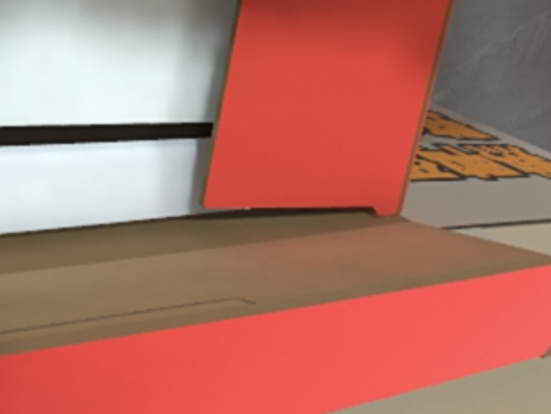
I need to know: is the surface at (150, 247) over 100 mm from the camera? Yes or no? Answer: Yes.
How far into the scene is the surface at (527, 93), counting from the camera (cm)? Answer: Approximately 70.2 cm.
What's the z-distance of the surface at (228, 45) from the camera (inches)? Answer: Approximately 10.2 in.
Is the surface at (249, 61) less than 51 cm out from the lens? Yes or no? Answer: Yes.
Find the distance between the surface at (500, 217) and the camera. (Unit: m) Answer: Approximately 0.337 m.
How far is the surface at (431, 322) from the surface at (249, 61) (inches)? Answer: Approximately 4.2 in.
